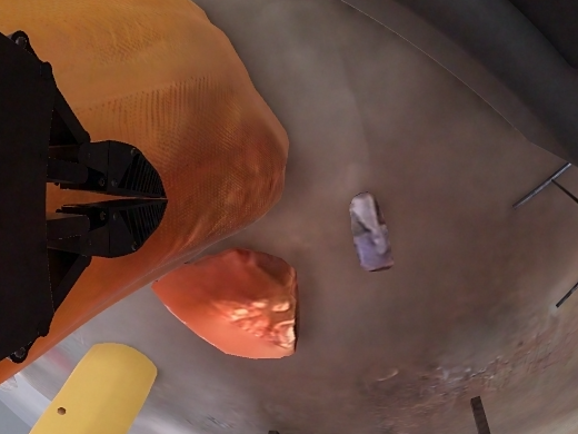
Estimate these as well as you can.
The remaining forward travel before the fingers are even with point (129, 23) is 21 mm.
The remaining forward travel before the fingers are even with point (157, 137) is 32 mm.
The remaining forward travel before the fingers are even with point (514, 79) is 54 mm.
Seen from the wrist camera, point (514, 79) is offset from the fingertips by 291 mm right.
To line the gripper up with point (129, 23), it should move 43 mm left and 140 mm up.
